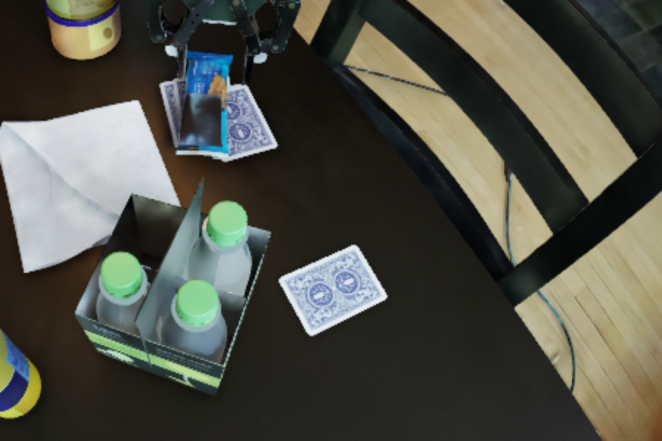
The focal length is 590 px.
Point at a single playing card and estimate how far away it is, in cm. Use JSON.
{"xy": [333, 294], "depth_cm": 54.2}
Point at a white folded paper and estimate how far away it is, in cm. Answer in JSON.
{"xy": [93, 158], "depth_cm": 57.7}
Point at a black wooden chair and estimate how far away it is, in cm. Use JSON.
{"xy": [493, 117], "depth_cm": 57.1}
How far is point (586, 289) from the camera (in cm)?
144.0
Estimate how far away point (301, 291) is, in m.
0.540
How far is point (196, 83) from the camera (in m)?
0.616
